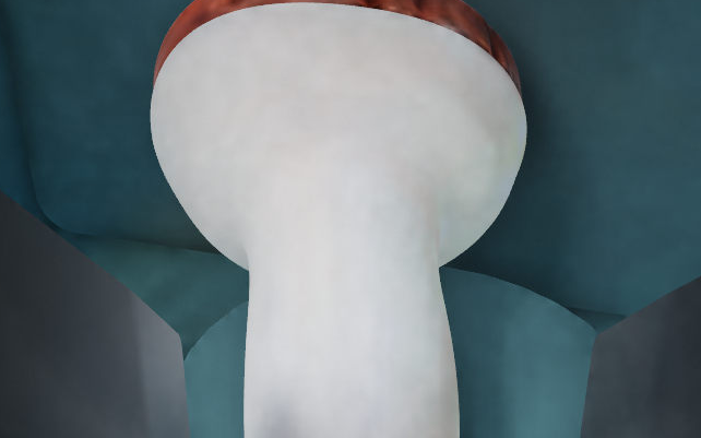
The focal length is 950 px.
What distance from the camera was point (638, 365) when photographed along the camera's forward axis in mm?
67

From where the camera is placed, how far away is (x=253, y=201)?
0.11 metres

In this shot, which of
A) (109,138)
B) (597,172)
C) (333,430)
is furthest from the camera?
(109,138)

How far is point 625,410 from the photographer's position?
0.07m

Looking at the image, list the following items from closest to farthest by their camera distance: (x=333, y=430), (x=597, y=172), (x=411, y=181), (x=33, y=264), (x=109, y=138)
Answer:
(x=33, y=264) < (x=333, y=430) < (x=411, y=181) < (x=597, y=172) < (x=109, y=138)

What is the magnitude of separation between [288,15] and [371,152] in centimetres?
1.7

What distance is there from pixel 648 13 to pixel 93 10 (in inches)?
3.29

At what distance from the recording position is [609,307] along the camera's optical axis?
15.1 centimetres

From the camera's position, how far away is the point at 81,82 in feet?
0.51

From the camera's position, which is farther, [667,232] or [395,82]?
[667,232]

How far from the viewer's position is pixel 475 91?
0.11m

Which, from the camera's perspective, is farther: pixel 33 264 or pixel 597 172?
pixel 597 172

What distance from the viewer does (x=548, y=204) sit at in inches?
5.71

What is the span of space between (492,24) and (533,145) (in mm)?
19

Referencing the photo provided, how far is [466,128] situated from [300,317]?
3.1 centimetres

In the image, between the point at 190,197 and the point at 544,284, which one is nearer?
the point at 190,197

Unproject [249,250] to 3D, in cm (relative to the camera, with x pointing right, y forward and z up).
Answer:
(-1.2, 10.9, -0.4)

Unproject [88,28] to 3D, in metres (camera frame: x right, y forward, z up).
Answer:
(-0.042, 0.151, 0.030)

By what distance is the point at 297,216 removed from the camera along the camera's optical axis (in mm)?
102

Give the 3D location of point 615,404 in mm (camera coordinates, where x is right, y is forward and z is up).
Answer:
(20, 72, -14)

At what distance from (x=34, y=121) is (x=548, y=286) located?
0.09 meters

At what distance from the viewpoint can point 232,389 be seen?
0.382ft

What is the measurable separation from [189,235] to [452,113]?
0.242ft
